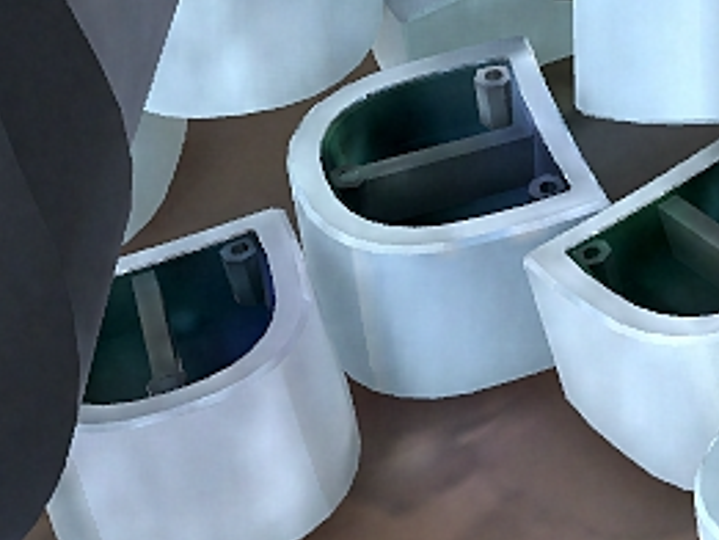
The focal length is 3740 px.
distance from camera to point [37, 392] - 25.8 centimeters
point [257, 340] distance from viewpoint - 53.9 centimeters
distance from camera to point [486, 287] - 55.1 centimeters
